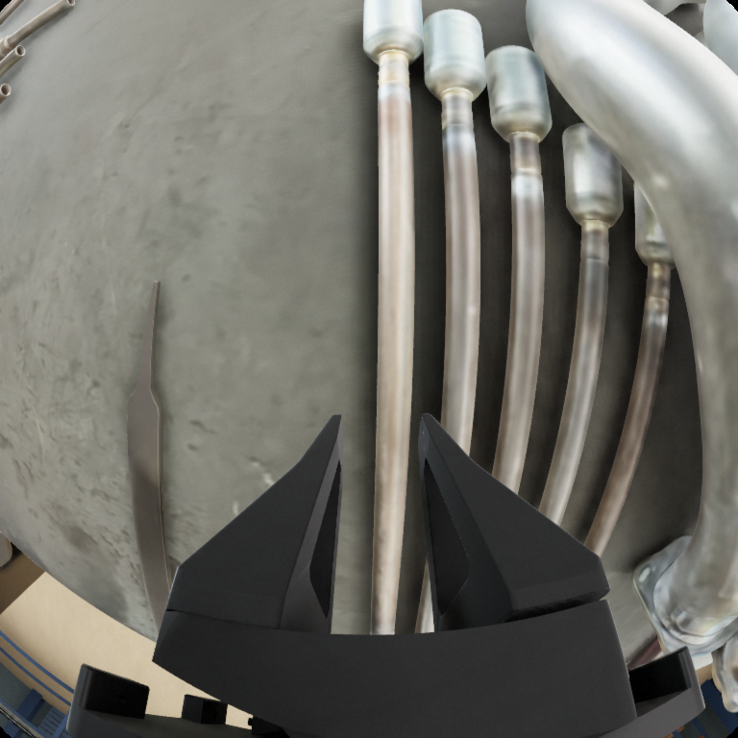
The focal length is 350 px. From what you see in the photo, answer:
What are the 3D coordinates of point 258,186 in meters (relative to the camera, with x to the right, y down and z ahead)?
(-0.048, -0.079, 0.134)

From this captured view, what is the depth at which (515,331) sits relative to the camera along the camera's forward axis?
0.13 metres

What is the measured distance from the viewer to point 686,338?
0.474 ft

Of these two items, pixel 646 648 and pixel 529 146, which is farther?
pixel 646 648

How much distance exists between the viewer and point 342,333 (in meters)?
0.14

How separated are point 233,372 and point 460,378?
9.5 cm

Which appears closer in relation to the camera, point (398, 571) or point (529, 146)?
point (529, 146)

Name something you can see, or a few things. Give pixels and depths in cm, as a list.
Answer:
- flat metal file [152, 570]: 16.3 cm
- metal tube [404, 21]: 9.6 cm

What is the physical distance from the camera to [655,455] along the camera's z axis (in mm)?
156

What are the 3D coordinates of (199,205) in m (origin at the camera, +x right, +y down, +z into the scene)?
(-0.076, -0.074, 0.135)

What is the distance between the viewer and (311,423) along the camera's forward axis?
0.15 metres

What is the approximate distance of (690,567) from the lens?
106mm

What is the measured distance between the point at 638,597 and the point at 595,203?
237 millimetres

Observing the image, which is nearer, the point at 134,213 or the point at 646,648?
the point at 134,213

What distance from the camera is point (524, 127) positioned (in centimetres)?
10.8

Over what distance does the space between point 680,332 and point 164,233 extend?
0.895ft

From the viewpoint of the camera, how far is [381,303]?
126 mm

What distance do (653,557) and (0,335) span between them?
467 millimetres
